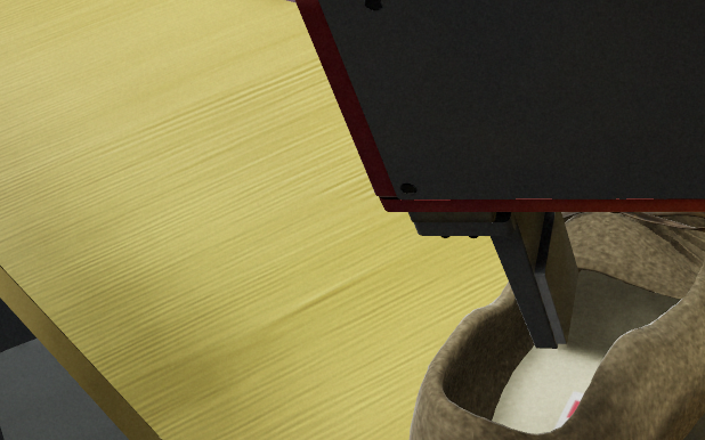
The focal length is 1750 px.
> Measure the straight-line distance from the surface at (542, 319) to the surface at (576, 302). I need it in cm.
16.8 centimeters.
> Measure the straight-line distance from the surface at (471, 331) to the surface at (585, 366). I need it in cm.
6.7 centimeters.
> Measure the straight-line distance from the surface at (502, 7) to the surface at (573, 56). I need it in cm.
2.1 centimeters.
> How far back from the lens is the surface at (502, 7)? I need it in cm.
39.5 centimeters.
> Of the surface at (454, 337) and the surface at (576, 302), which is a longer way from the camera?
The surface at (576, 302).
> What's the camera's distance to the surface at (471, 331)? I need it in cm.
57.1 centimeters.
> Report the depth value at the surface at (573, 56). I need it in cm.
40.3 centimeters.
